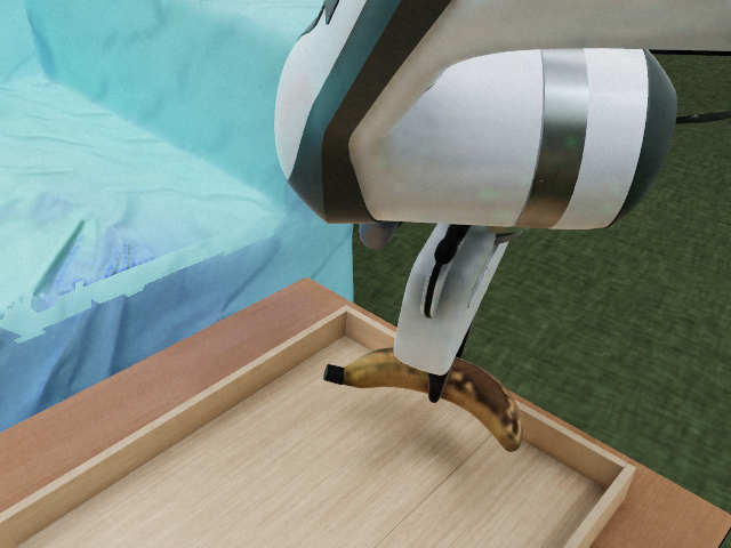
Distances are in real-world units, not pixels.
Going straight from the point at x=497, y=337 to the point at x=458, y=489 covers 97.8 cm.
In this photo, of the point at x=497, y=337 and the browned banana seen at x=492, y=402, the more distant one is the point at x=497, y=337.
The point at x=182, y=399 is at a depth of 67.0 cm.
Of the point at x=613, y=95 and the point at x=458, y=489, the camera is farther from the point at x=458, y=489.
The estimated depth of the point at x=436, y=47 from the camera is 21.5 cm.
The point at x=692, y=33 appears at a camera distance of 17.1 cm.
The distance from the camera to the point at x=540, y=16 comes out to 18.2 cm.
